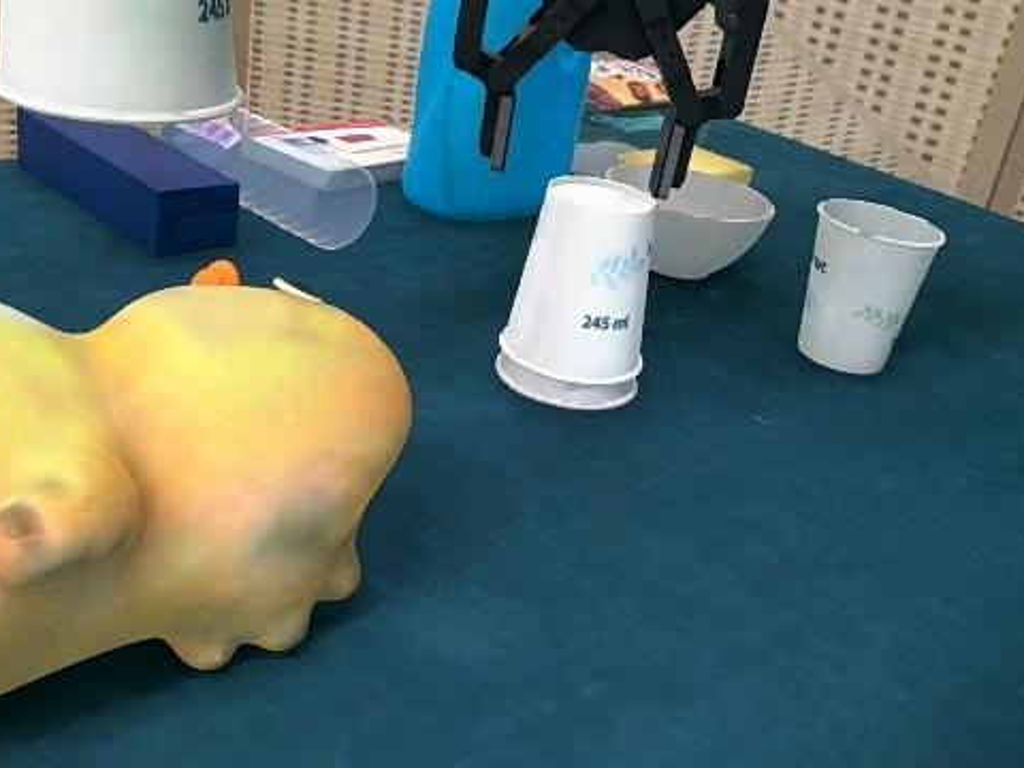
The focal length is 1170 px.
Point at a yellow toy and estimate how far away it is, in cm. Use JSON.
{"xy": [220, 397], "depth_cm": 32.5}
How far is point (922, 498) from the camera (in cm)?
56.4
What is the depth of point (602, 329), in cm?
56.4
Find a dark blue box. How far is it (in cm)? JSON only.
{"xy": [101, 176], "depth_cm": 66.6}
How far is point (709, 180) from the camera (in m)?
0.829
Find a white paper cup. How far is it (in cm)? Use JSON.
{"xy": [566, 267], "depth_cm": 55.4}
